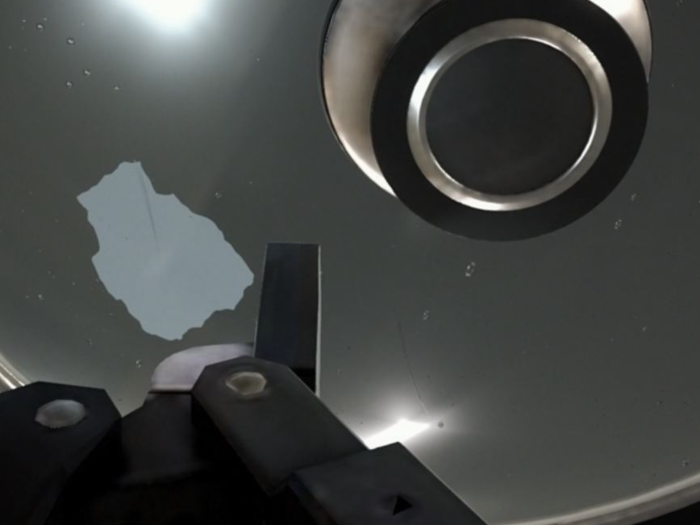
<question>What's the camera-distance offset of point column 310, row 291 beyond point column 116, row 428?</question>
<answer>3.3 centimeters.</answer>
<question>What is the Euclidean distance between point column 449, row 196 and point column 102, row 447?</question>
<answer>10.0 centimeters.</answer>
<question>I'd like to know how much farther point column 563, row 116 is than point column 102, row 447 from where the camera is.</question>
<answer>8.0 centimeters.</answer>
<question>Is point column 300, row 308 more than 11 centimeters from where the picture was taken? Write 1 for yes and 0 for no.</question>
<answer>1</answer>
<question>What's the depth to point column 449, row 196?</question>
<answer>19.9 centimeters.</answer>
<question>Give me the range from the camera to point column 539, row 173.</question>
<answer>19.8 centimeters.</answer>
